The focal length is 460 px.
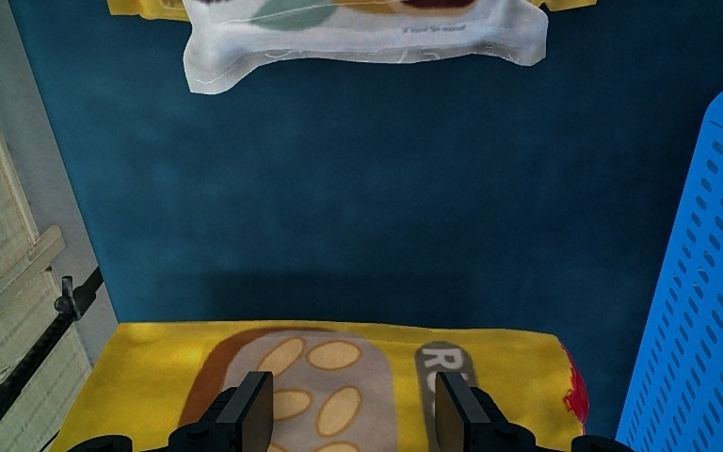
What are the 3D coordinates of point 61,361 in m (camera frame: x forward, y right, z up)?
(1.136, -0.735, -0.331)

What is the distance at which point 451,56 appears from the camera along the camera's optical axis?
12.2 centimetres

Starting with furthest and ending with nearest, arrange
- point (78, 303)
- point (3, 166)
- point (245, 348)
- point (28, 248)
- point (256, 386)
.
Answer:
point (28, 248)
point (3, 166)
point (78, 303)
point (245, 348)
point (256, 386)

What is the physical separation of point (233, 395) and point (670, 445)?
0.198m

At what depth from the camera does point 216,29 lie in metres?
0.108

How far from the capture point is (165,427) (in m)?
0.147

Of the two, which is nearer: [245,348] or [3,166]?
[245,348]

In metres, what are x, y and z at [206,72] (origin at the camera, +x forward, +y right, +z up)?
(0.121, -0.040, 0.040)

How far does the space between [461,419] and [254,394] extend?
5.5 centimetres

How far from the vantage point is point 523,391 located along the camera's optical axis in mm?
158

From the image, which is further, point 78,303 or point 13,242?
point 13,242

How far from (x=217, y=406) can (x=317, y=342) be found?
2.09 inches

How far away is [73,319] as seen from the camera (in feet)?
2.374

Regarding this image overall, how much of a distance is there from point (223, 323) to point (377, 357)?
0.197 feet

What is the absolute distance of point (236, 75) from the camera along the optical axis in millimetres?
124

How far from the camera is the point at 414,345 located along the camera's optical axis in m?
0.177

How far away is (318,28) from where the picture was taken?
4.21 inches

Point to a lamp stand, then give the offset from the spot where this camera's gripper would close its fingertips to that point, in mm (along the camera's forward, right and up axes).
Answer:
(17, 380), offset (462, -447, -147)
